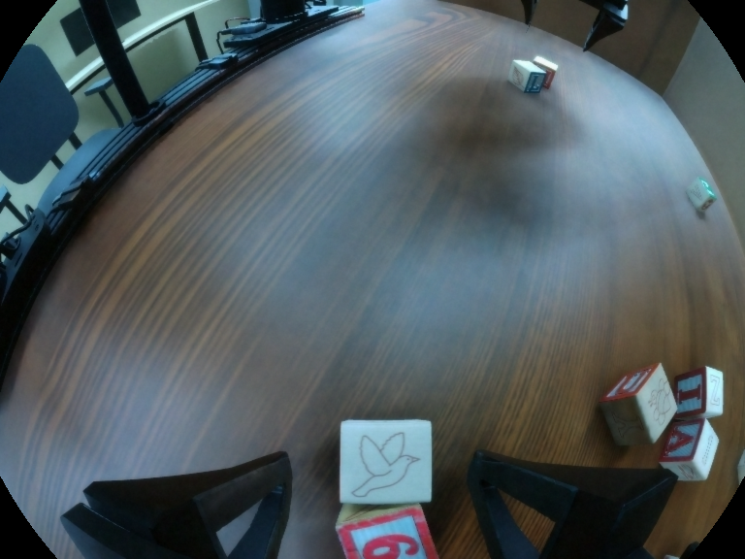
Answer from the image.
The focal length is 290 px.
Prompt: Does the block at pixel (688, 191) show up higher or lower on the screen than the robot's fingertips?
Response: The block at pixel (688, 191) is higher in the photo.

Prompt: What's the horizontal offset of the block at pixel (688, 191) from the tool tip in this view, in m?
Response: Around 0.389 m to the right.

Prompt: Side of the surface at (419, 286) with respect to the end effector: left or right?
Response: Hmm, right.

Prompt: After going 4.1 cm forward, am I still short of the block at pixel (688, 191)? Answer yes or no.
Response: Yes

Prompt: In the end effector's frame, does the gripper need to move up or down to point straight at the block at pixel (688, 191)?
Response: Move the gripper up.

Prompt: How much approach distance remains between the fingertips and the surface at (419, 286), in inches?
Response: The surface at (419, 286) is 1.8 in ahead.

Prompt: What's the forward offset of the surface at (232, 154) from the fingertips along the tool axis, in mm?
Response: About 92 mm.

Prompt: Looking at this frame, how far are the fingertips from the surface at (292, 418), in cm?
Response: I'd put it at 4.4 cm.

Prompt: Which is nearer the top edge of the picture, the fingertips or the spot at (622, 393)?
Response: The spot at (622, 393) is closer to the top edge than the fingertips.

